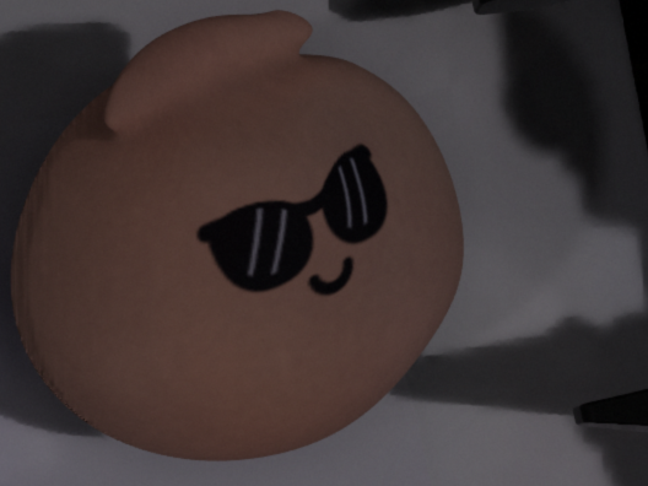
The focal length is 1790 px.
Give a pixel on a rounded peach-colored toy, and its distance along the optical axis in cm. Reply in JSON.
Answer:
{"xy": [184, 293], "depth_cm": 32.5}

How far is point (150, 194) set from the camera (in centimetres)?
32.6

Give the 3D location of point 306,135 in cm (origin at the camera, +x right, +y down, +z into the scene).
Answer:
(-0.3, -2.0, 33.3)

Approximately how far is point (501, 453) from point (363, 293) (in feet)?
0.339

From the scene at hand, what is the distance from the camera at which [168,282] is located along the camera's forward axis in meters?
0.325

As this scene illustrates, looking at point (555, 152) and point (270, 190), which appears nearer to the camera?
point (270, 190)

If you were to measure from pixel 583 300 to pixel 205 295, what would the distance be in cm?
14.1

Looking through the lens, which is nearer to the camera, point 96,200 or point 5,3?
point 96,200

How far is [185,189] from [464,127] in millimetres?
120

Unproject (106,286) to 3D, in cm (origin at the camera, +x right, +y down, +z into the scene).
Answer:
(-4.0, 0.8, 32.8)

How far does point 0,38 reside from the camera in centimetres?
39.2

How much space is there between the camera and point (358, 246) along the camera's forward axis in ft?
1.103

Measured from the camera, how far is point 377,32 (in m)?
0.422

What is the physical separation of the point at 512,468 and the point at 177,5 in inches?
5.32

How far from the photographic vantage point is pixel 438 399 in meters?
0.423

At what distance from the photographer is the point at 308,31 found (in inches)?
13.68

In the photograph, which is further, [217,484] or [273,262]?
[217,484]

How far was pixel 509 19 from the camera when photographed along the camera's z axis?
434mm
